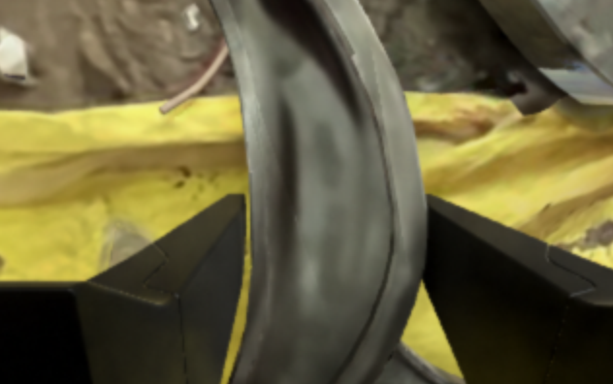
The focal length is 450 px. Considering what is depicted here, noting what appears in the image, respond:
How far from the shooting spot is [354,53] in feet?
0.306

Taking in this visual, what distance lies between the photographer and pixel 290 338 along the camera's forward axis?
0.105 m

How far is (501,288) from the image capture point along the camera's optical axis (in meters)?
0.074

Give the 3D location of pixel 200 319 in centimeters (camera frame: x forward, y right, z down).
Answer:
(6.8, -1.6, 1.9)

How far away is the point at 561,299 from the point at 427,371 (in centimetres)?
14.0

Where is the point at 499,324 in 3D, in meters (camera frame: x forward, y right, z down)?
(0.076, 0.030, 0.021)

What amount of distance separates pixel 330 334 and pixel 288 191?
0.034 meters

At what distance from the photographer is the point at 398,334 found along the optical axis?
0.102 meters

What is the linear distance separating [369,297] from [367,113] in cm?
4.1

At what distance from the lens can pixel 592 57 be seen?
15.3cm

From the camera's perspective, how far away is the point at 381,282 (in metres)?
0.104

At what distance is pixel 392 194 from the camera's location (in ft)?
0.319

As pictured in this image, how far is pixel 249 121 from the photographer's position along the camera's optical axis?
94mm

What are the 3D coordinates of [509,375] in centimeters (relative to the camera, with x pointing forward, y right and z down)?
(7.4, 3.1, 2.8)

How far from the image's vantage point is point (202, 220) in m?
0.085

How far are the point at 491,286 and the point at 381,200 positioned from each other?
3.1 centimetres
